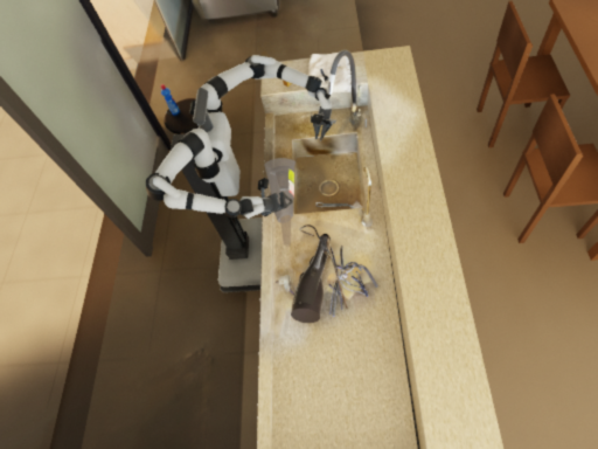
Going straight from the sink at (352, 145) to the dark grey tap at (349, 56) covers 0.53 m.
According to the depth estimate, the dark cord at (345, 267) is 1.71 m from the camera.
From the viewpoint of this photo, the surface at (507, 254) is 2.78 m away.
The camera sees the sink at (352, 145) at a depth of 2.19 m.
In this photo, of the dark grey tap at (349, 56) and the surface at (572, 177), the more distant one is the surface at (572, 177).
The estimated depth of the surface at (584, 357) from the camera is 2.41 m.
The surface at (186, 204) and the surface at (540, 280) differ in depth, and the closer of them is the surface at (186, 204).
